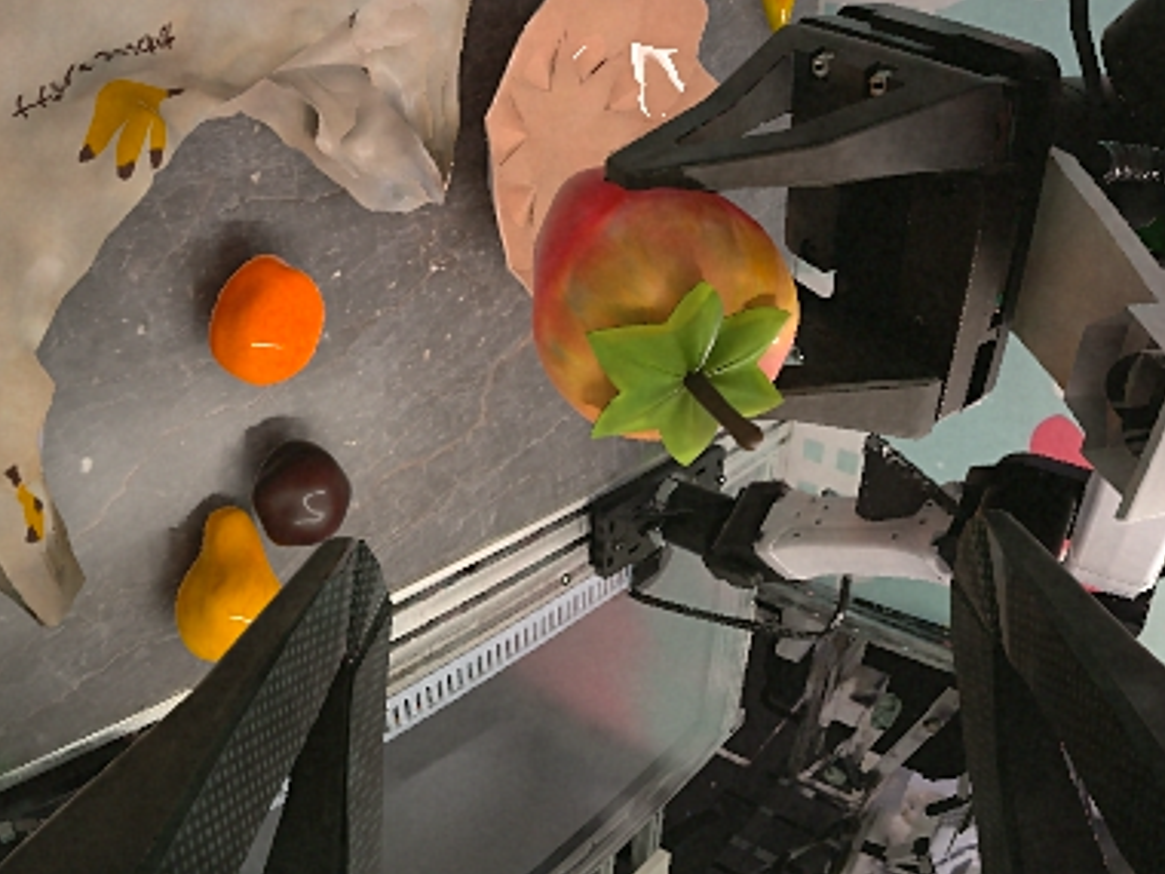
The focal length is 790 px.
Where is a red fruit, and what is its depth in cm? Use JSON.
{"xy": [703, 277], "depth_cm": 13.6}
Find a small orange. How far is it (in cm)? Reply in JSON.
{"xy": [252, 335], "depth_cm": 33.1}
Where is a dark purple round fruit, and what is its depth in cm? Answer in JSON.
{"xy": [305, 510], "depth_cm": 38.5}
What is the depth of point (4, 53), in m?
0.20
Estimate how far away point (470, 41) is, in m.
0.44
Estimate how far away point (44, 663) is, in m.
0.30
